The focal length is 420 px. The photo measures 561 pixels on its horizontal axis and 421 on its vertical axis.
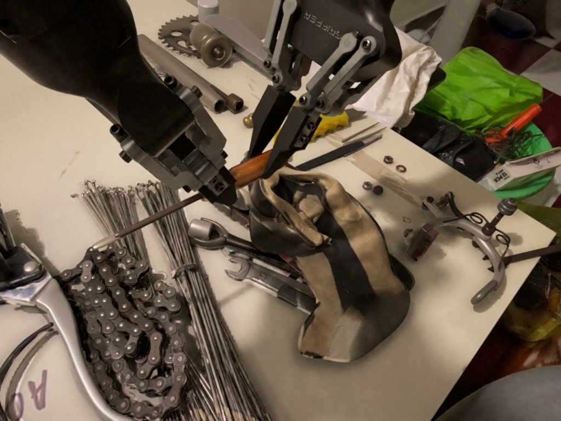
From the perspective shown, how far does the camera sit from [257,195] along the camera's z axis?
15.77 inches

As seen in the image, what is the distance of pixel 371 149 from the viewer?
0.531m

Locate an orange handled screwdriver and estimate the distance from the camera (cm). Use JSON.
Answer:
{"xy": [108, 241], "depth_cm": 26.1}

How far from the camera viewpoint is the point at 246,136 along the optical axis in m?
0.520

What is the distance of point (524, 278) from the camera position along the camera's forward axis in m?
0.426

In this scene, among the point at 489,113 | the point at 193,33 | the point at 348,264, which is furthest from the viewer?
the point at 489,113

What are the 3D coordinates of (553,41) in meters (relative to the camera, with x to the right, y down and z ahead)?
(1.043, -0.647, 1.624)

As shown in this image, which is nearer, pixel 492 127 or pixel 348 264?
pixel 348 264

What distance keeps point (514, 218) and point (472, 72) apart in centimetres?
62.8

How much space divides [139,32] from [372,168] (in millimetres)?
420

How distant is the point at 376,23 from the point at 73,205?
1.091 ft

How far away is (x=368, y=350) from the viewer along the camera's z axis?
336 millimetres

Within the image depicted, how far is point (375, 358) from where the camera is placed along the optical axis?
1.161 feet

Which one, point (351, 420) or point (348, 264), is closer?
point (351, 420)

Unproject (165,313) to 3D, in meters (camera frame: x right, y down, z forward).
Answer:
(-0.090, 0.081, 0.331)

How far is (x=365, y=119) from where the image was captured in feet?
1.876

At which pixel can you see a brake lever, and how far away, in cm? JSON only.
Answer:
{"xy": [22, 285], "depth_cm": 33.2}

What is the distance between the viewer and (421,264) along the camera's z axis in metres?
0.423

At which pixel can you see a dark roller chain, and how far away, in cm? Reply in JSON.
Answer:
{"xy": [130, 302], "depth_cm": 34.4}

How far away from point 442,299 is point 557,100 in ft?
4.151

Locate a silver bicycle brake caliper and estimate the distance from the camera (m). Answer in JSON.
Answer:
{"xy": [422, 233], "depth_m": 0.398}
